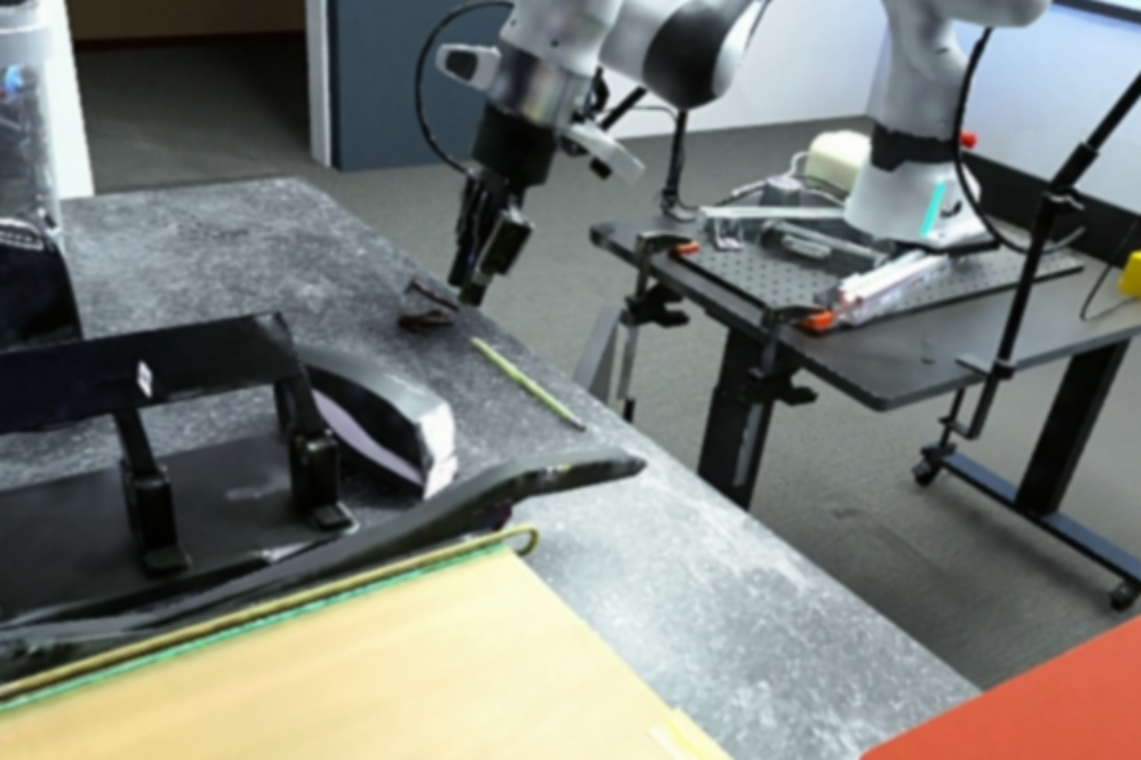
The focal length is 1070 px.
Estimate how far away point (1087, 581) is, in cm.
233.8
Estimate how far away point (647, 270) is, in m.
1.520
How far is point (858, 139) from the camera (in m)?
1.837
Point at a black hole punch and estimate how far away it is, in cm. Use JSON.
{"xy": [161, 512], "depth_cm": 66.3}
